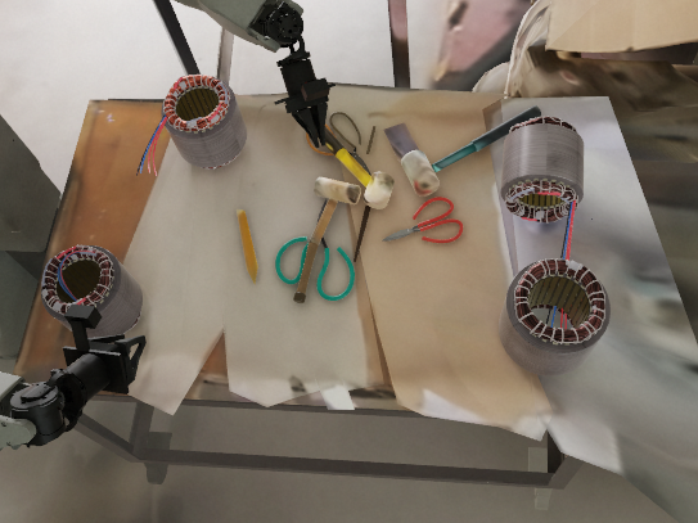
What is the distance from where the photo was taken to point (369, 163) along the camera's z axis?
164.1 centimetres

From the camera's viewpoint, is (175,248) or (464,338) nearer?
(464,338)

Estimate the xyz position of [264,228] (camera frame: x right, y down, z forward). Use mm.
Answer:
(-165, -65, 1607)

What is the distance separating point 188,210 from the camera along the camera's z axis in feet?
5.348

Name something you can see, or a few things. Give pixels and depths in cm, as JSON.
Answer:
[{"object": "upright stator", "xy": [528, 354], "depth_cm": 134.1}, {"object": "brown cardboard sheet", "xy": [456, 320], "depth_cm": 148.9}, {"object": "teal handled mallet", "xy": [410, 166], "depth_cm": 157.7}]

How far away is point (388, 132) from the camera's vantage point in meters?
1.662

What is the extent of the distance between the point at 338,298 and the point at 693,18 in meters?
1.041

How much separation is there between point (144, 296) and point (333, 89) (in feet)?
1.889

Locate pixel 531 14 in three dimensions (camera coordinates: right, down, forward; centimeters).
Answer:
(48.1, -65.0, 216.0)

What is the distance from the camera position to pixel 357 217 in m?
1.594

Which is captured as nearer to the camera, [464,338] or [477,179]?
[464,338]

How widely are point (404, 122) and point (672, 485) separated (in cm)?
82.3

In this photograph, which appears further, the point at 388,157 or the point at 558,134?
the point at 388,157

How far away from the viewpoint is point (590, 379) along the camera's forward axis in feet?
4.674

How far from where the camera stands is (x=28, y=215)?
6.063 ft

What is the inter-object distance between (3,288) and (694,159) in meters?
1.823

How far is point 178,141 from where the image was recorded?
158.1cm

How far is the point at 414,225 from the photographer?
62.02 inches
